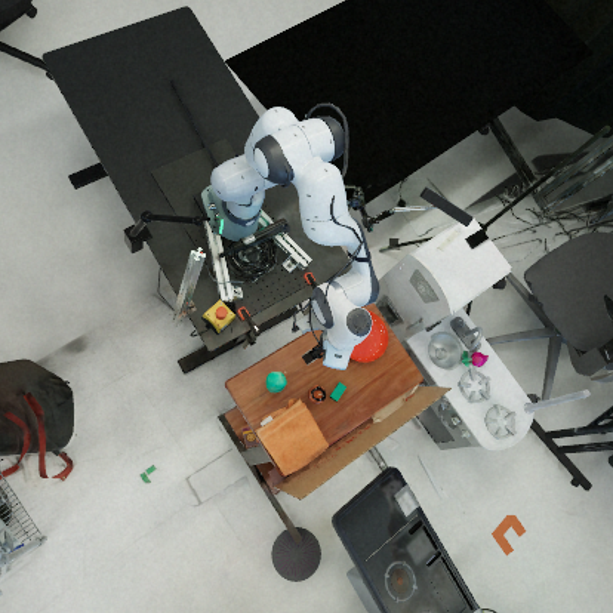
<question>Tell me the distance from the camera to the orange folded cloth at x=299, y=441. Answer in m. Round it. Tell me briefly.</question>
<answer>About 1.8 metres from the camera.</answer>
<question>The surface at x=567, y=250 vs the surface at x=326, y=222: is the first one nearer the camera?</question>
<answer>No.</answer>
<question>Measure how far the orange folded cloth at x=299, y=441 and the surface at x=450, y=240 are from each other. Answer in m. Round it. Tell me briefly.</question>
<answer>Roughly 0.9 metres.</answer>
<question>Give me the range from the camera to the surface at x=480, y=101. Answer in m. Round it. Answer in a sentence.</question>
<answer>It's roughly 2.5 metres from the lens.</answer>
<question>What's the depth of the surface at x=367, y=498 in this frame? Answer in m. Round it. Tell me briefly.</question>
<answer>2.3 metres.</answer>
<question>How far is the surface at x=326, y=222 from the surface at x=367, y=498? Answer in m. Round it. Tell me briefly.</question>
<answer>Around 1.3 metres.</answer>
